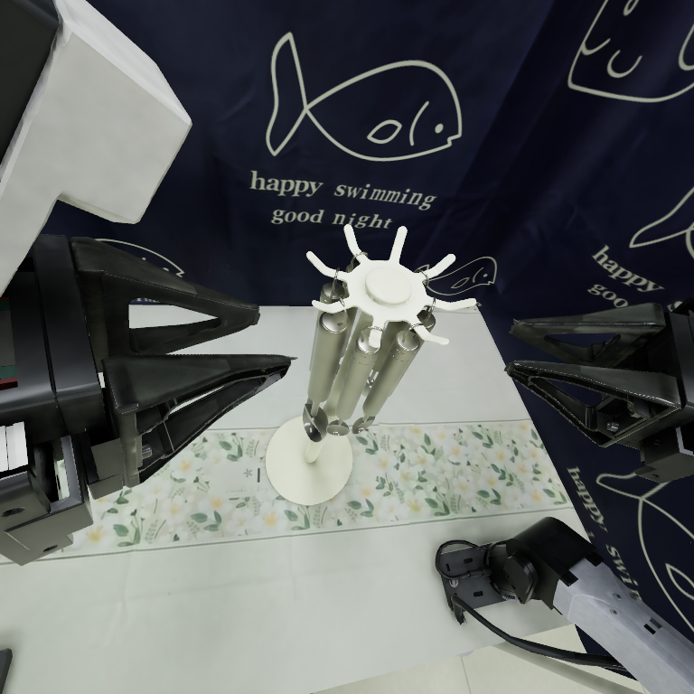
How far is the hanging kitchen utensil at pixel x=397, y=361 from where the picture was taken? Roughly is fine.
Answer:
about 19 centimeters
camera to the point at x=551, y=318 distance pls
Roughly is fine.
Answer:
about 21 centimeters
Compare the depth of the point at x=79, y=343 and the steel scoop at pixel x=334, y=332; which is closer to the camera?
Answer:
the point at x=79, y=343
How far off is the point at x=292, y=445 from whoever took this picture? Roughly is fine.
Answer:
about 53 centimeters
